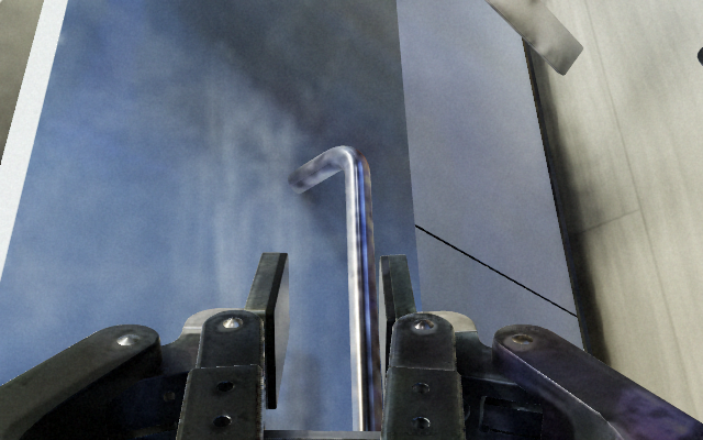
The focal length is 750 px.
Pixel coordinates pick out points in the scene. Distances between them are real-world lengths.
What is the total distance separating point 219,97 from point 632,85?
35.21 inches

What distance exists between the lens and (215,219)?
219 mm

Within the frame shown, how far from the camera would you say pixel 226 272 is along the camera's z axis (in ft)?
0.703

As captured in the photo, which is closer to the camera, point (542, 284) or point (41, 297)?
point (41, 297)

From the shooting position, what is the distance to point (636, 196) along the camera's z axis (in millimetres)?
948

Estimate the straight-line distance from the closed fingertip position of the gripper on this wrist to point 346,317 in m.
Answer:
0.058

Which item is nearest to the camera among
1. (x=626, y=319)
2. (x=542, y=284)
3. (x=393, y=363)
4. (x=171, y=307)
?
(x=393, y=363)

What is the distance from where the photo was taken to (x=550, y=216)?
933 mm

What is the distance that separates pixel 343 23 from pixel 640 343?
0.691 meters

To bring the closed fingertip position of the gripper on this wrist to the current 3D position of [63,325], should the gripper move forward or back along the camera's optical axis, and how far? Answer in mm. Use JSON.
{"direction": "back", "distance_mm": 19}

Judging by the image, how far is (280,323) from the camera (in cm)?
16.6

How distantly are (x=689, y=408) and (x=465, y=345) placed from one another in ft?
2.517

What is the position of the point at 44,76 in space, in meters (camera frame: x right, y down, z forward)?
(-0.081, -0.038, 0.197)

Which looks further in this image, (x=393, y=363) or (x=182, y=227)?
(x=182, y=227)

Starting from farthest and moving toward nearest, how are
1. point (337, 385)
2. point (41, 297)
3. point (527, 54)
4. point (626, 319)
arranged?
point (527, 54)
point (626, 319)
point (337, 385)
point (41, 297)

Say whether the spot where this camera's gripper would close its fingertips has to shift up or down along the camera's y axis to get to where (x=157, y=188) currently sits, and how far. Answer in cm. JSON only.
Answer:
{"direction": "up", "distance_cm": 2.6}

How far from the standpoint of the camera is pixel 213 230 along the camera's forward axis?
0.217m

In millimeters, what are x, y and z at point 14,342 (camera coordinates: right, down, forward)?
(-73, 26, 161)

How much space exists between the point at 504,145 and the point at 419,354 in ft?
2.641

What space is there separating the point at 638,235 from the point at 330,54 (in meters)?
0.728

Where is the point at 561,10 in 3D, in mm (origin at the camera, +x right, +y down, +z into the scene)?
(326, -324, 1156)

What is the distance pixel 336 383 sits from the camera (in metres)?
0.231

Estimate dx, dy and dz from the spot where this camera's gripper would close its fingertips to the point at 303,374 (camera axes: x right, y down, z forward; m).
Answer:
(-0.010, 0.028, 0.032)

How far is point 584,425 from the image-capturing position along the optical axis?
11.8 cm

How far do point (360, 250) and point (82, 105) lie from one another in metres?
0.085

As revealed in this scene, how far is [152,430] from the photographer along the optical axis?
0.458 ft

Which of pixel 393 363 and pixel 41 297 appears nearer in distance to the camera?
pixel 393 363
